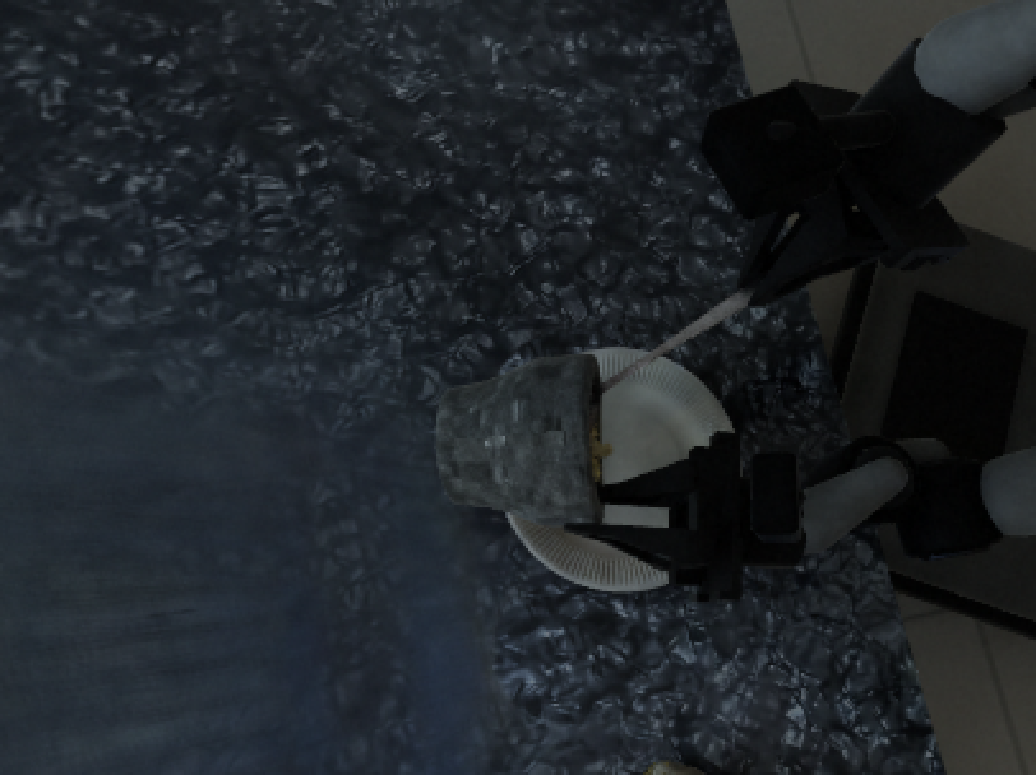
Question: Before I do anything, I need to know how wide the dark grey stone mortar is. Measure in centimeters.
Answer: 9.3 cm

